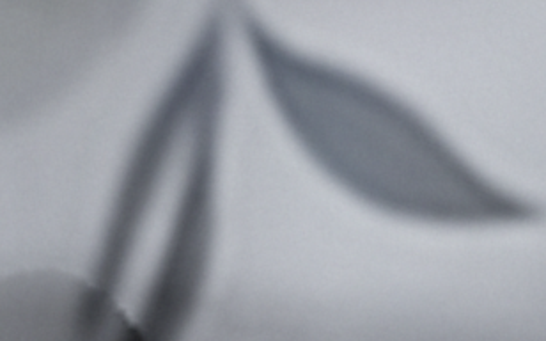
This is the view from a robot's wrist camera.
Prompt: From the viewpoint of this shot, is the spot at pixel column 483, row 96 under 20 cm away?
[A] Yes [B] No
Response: [A] Yes

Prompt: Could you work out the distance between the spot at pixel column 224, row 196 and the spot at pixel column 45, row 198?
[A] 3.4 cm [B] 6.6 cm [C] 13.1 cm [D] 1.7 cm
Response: [D] 1.7 cm

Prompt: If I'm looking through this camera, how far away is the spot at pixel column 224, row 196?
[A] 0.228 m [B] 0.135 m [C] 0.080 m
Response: [B] 0.135 m

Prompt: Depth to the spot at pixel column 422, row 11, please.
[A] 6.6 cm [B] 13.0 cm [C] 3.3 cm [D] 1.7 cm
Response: [B] 13.0 cm

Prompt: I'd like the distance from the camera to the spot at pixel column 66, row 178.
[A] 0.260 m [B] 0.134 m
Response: [B] 0.134 m

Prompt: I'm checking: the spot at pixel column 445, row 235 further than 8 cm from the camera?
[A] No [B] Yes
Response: [B] Yes

